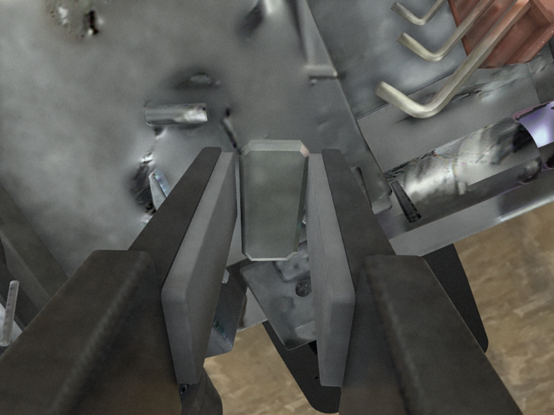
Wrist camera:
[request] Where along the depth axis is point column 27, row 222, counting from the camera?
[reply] 10.0 inches.
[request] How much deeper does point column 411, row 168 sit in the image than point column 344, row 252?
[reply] 12.1 inches.
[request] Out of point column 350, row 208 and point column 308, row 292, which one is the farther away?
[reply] Point column 308, row 292.
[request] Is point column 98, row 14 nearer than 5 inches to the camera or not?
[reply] No.
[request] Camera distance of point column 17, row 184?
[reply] 10.0 inches.
